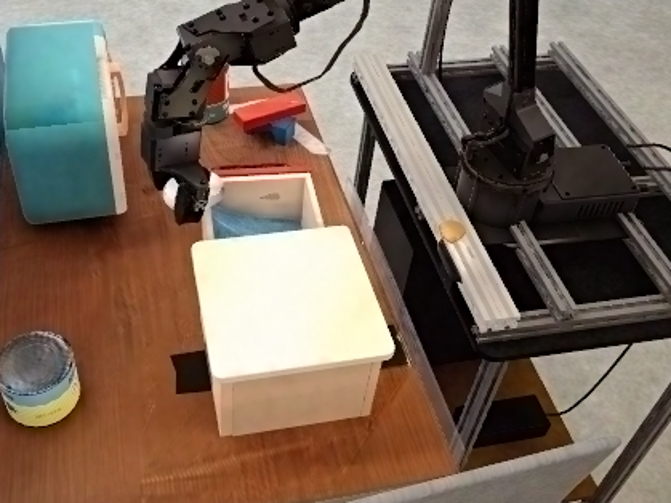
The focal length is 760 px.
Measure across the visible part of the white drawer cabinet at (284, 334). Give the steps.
Physical span ≈ 17.0 cm
Opposite edges: (269, 234), (299, 425)
Span in pixels = √((299 − 269)² + (425 − 234)²) = 193 px
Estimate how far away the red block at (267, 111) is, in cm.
97.1
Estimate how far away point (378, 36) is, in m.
2.449
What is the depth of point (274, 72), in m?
2.267
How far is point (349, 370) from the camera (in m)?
0.625
